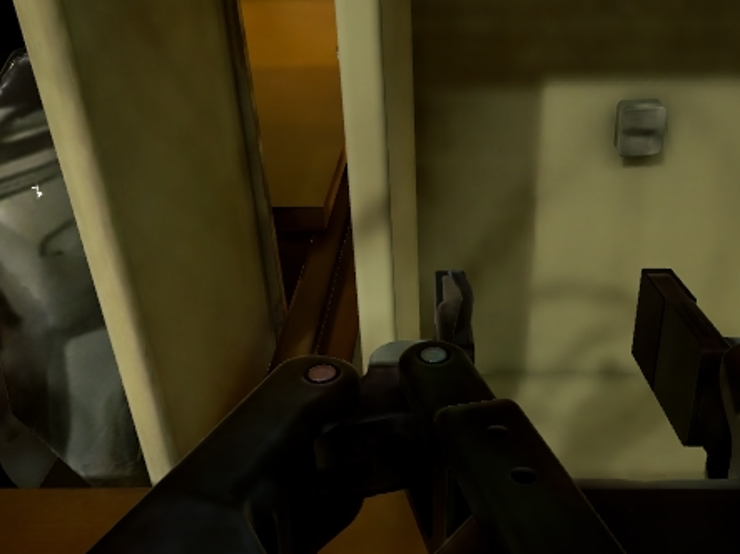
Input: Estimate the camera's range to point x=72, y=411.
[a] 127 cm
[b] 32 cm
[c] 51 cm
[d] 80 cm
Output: b
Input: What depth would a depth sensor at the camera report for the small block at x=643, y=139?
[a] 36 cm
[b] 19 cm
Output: a
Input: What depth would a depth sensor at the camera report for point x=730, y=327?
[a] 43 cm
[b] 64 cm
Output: a
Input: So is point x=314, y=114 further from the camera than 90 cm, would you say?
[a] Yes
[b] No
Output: b
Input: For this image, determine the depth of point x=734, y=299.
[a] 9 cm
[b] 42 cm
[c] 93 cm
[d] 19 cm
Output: b
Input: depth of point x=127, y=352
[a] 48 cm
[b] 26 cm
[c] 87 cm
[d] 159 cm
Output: b
